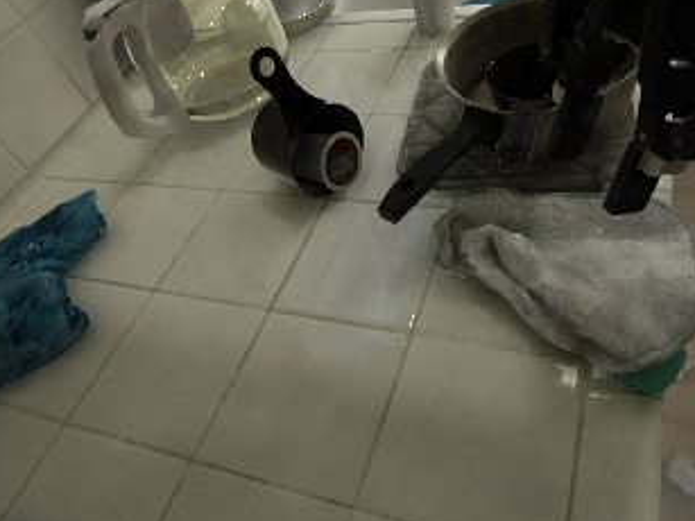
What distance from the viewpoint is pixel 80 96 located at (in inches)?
26.64

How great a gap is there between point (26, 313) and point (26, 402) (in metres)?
0.066

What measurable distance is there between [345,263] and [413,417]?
0.136m

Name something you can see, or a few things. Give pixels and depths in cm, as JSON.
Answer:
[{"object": "glass coffee carafe", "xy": [166, 3], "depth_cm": 51.0}, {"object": "blue cloth", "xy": [12, 284], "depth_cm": 46.2}, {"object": "grey cloth", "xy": [578, 263], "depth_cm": 33.5}, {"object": "black scoop", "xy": [293, 112], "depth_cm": 41.5}]

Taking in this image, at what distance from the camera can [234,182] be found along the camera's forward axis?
0.530 meters

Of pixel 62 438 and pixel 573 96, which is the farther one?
pixel 62 438

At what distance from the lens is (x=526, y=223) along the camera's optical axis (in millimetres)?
385

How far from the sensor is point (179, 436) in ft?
1.240

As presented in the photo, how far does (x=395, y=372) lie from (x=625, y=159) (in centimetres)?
19.1

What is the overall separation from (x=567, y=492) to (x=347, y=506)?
11.9 cm

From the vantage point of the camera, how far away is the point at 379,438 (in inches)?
13.08

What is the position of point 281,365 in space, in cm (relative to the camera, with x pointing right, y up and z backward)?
(-4.1, -7.0, -38.6)

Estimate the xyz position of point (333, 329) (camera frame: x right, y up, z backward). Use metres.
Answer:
(-0.006, -0.047, -0.391)

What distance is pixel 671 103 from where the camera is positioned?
0.213m

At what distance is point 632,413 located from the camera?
29.0cm

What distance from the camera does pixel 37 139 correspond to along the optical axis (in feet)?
2.097

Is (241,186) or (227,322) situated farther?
(241,186)

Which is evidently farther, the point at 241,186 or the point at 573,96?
the point at 241,186
